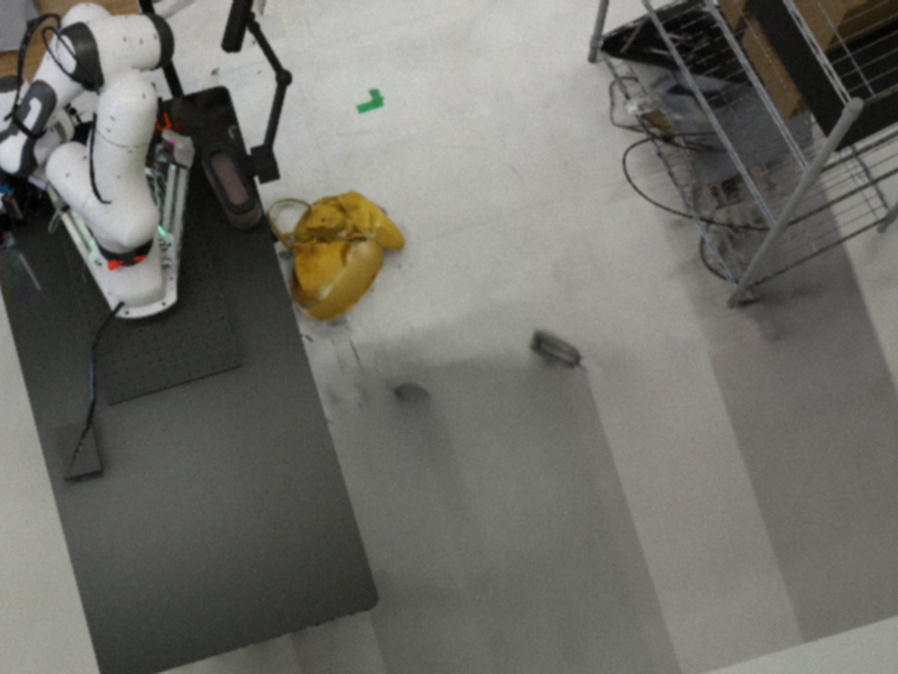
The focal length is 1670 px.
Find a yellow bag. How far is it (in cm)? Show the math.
Position in the image: (347, 261)
Endpoints: (324, 196), (358, 300)
Apparent size = sqrt((358 - 324)^2 + (300 - 196)^2) = 109 px
Actual size: about 28.5 cm
Depth = focal length * actual size / apparent size = 1670 * 28.5 / 109 = 436.7 cm
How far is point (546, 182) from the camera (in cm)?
446.3
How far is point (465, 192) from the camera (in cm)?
445.3
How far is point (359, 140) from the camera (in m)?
4.477
